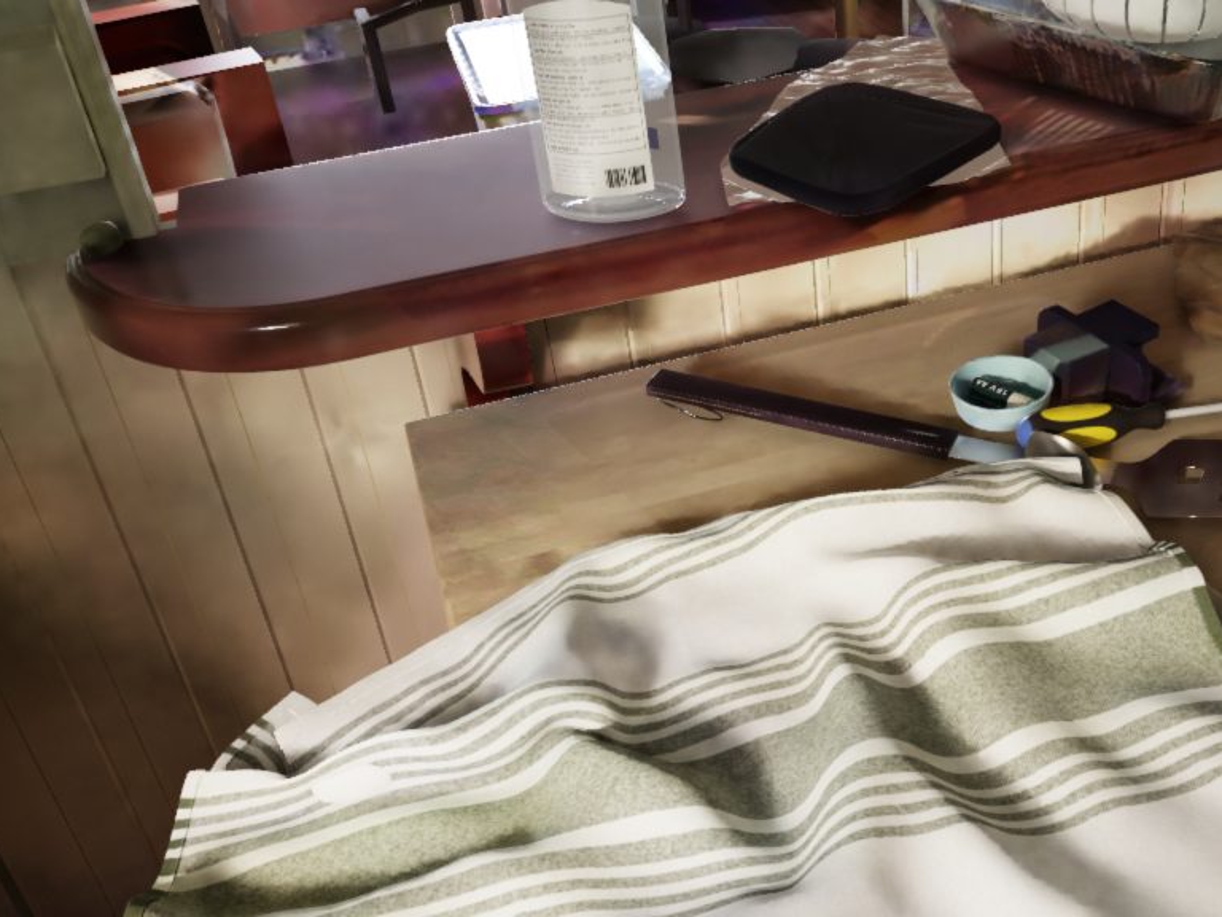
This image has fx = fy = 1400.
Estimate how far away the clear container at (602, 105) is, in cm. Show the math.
Real span ≈ 9.7 cm
Edge pixels: (526, 115), (672, 97)
Span in the image = √((672 - 526)² + (115 - 97)²) = 147 px
Depth = focal length × real span / span in the image = 1400 × 9.7 / 147 = 92.4 cm
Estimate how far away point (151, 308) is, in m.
0.879
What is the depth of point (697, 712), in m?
0.752
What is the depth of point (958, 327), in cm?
110.5
